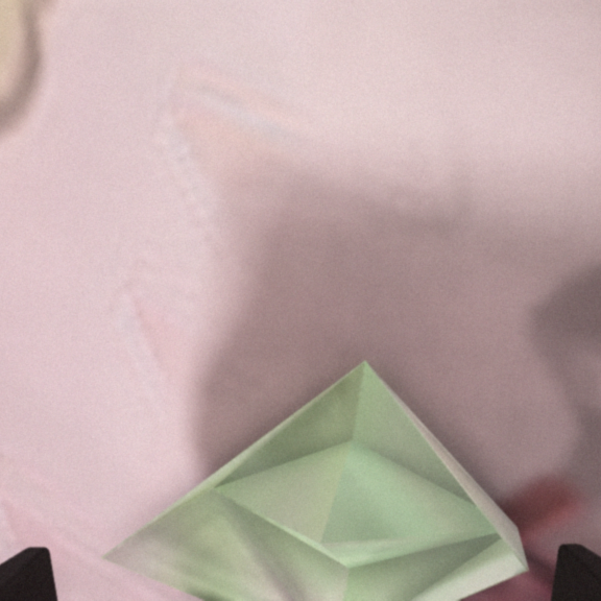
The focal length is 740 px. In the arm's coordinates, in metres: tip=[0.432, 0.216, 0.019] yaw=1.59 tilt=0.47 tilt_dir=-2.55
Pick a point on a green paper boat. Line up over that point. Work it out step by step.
Green paper boat: pixel (325, 509)
Where the gripper would land: (326, 551)
Offset right in the image ~ 0.000 m
Offset up in the image ~ 0.008 m
Image right, in the arm's axes = (cos(yaw), sin(yaw)) = (cos(1.59), sin(1.59)) = (-0.019, 1.000)
Image up, in the arm's axes = (-sin(yaw), cos(yaw)) = (-1.000, -0.019)
Move = offset right * image right + offset up * image up = 0.000 * (-0.019, 1.000) + 0.008 * (-1.000, -0.019) = (-0.008, 0.000) m
Goal = tip + move = (0.432, 0.216) + (-0.008, 0.000) = (0.424, 0.216) m
Distance to move = sqrt((-0.008)**2 + 0.000**2) = 0.008 m
Lined up already (within 0.02 m)? 0.008 < 0.02, so yes
